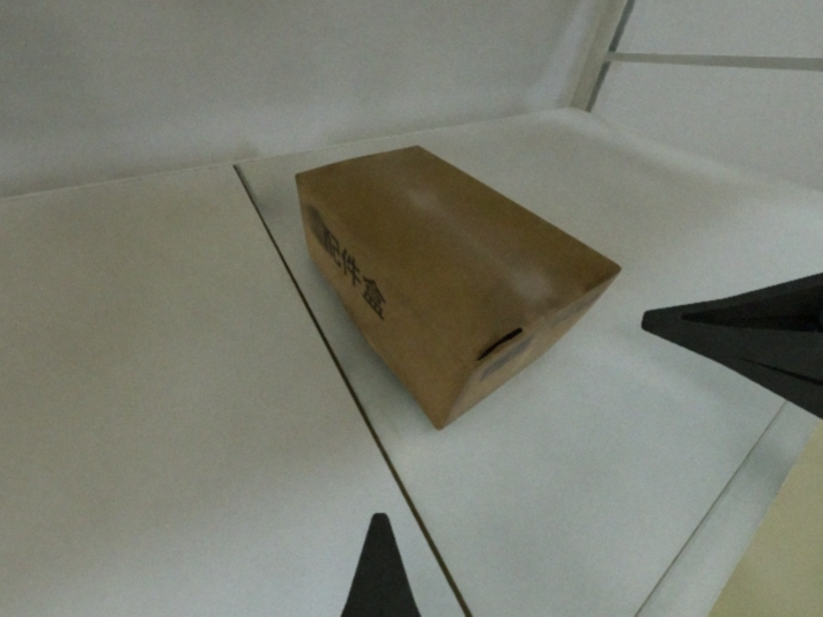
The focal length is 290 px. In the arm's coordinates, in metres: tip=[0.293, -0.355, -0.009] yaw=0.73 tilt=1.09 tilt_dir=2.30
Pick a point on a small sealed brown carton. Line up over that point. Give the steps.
Small sealed brown carton: at (462, 288)
Spot straight below the gripper: (380, 552)
Error right in the image: about 0.038 m
Error up in the image: about 0.081 m
Image right, in the arm's axes = (cos(yaw), sin(yaw)) = (cos(0.73), sin(0.73)) = (0.745, 0.667)
Image up, in the arm's axes = (-sin(yaw), cos(yaw)) = (-0.667, 0.745)
Move = error right * image right + error up * image up = 0.038 * (0.745, 0.667) + 0.081 * (-0.667, 0.745) = (-0.026, 0.086) m
Target = tip + move = (0.293, -0.355) + (-0.026, 0.086) = (0.267, -0.269) m
Distance to move = sqrt((-0.026)^2 + 0.086^2) = 0.090 m
Already lined up (within 0.02 m)? 0.090 >= 0.02, so no
